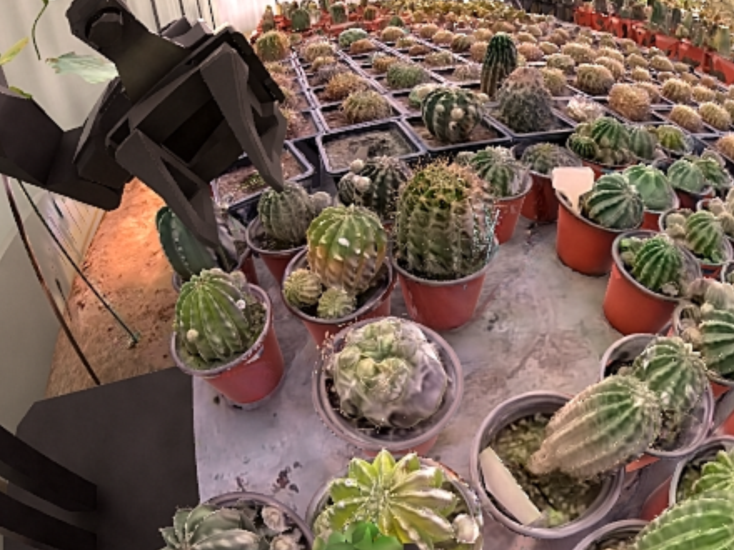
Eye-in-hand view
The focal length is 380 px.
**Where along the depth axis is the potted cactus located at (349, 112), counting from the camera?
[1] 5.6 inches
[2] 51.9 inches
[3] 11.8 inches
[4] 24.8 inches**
[4] 24.8 inches

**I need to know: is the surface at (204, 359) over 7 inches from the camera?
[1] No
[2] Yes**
[2] Yes

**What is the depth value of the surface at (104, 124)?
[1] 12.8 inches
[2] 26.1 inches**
[1] 12.8 inches

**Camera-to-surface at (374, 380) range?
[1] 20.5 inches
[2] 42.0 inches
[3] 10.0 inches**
[3] 10.0 inches

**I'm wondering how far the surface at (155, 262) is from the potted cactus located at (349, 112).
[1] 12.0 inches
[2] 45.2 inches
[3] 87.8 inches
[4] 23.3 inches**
[2] 45.2 inches

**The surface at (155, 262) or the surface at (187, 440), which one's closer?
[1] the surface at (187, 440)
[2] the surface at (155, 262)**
[1] the surface at (187, 440)

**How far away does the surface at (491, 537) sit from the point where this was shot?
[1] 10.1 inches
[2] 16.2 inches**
[1] 10.1 inches

